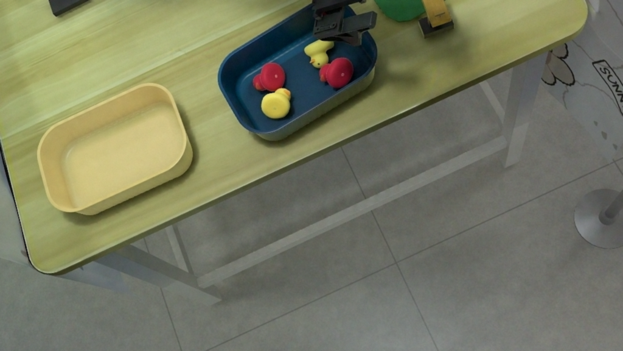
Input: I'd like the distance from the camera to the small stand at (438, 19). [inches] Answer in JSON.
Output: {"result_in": 40.7}
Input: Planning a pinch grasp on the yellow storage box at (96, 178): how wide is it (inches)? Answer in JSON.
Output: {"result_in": 6.4}
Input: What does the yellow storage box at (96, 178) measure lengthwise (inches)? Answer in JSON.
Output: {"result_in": 9.5}
